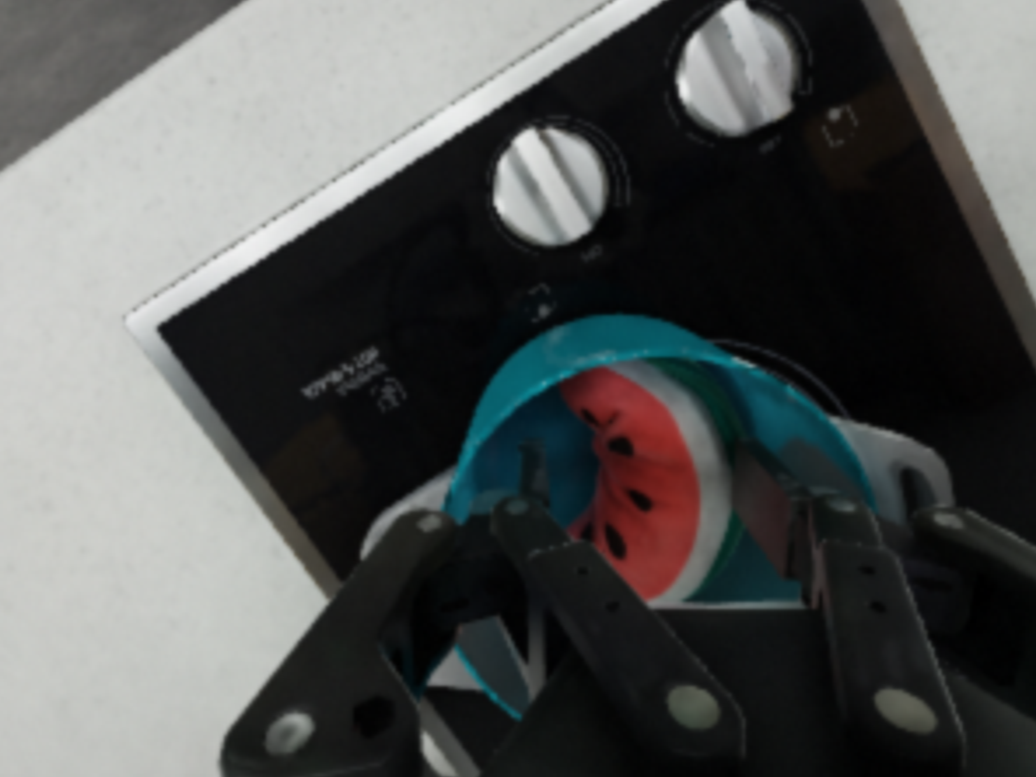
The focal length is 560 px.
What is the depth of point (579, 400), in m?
0.176
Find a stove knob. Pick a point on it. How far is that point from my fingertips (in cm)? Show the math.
Where the fingertips would meet: at (638, 466), depth ≈ 16.9 cm
Stove knob: at (719, 92), depth ≈ 19.1 cm
Ahead = object depth - fingertip depth = 19.1 - 16.9 = 2.2 cm
Right of the fingertips ≈ 3.4 cm
Down from the fingertips ≈ -12.2 cm
Straight-line distance = sqrt(ahead^2 + right^2 + down^2) = sqrt(2.2^2 + 3.4^2 + (-12.2)^2) = 12.9 cm
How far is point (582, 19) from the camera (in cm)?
19.3
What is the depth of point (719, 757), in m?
0.061
